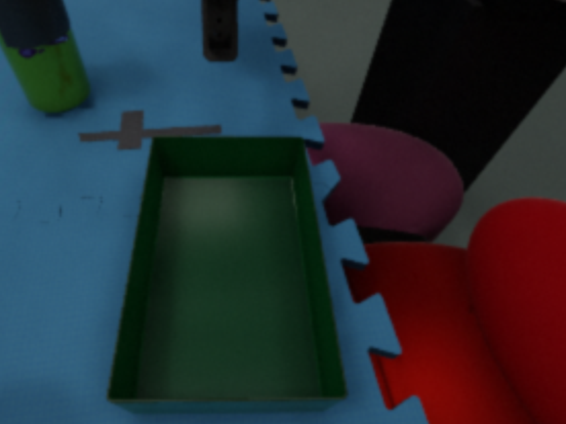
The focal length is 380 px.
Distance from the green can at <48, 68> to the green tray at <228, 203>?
The distance from the green tray at <228, 203> to the green can at <48, 68> is 18.4 cm.
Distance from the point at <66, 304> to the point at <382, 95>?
The distance from the point at <382, 95> to the point at <66, 304> is 45.4 cm.
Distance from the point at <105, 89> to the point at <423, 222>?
The distance from the point at <423, 222> to the point at <105, 89> is 34.3 cm.
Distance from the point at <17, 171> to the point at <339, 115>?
The distance from the point at <339, 115> to the point at <17, 171> is 81.8 cm.
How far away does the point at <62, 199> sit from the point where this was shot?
The point at <62, 199> is at a depth of 26.2 cm.
